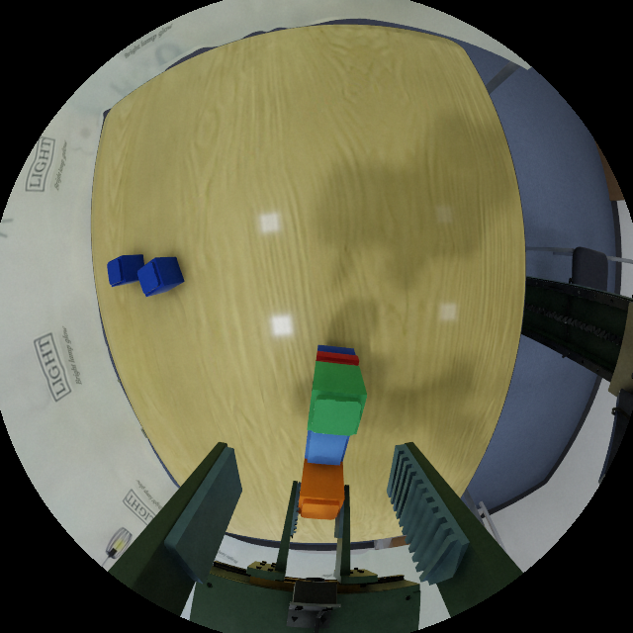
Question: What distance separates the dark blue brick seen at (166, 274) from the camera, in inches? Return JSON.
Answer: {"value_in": 7.9}

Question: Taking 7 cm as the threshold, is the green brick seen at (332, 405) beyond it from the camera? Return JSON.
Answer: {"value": true}

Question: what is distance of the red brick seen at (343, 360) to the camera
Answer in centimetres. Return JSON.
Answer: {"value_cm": 16.5}

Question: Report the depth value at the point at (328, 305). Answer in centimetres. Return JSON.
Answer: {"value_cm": 22.9}

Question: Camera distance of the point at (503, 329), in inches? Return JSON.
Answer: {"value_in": 8.8}

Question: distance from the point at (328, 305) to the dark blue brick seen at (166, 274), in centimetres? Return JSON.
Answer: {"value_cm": 17.5}

